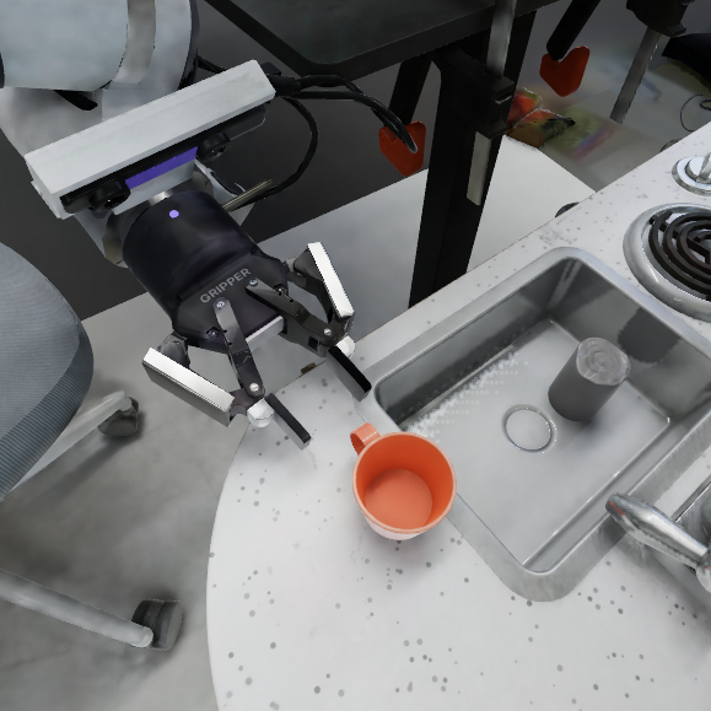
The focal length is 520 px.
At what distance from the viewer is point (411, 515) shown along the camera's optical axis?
1.037 ft

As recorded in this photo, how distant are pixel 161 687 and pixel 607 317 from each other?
2.484 ft

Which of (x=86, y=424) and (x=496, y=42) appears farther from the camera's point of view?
(x=86, y=424)

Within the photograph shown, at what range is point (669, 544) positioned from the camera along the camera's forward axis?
277mm

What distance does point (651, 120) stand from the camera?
5.031 ft

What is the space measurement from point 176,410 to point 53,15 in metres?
0.79

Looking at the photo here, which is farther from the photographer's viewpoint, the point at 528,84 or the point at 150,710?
the point at 528,84

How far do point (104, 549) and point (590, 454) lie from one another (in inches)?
29.84

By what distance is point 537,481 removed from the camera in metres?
0.40

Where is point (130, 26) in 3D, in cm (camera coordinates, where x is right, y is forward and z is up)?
(-12.5, 29.5, 18.4)

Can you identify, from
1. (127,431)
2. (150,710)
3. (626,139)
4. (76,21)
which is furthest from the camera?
(626,139)

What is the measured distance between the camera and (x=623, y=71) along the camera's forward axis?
5.518ft

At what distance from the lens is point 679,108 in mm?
1574

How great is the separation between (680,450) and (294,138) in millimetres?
1334

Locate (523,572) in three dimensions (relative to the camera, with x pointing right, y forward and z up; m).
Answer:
(0.097, 0.301, -0.126)

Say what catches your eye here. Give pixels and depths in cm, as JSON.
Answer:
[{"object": "stove knob", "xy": [710, 170], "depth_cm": 48.4}, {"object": "dark grey cylinder", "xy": [586, 387], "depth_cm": 39.3}, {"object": "orange cup", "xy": [413, 497], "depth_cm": 32.2}]

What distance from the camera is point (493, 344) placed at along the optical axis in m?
0.46

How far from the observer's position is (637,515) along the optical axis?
0.29m
